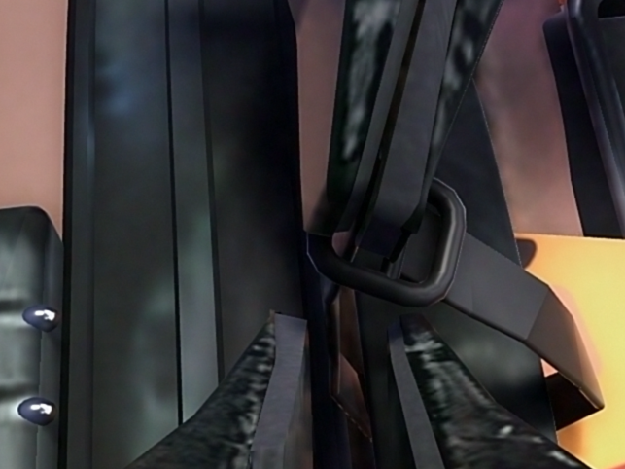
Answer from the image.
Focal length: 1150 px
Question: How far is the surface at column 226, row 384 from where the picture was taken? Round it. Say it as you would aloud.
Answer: Twelve centimetres.

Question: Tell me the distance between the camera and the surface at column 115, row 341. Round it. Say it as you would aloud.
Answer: Twenty centimetres.

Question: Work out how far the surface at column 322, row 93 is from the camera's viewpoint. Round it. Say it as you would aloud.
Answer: Twelve centimetres.

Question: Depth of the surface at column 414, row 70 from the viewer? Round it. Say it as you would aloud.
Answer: Eleven centimetres.

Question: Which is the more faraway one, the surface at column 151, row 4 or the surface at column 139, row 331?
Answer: The surface at column 151, row 4.

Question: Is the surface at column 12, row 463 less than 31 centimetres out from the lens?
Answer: Yes.

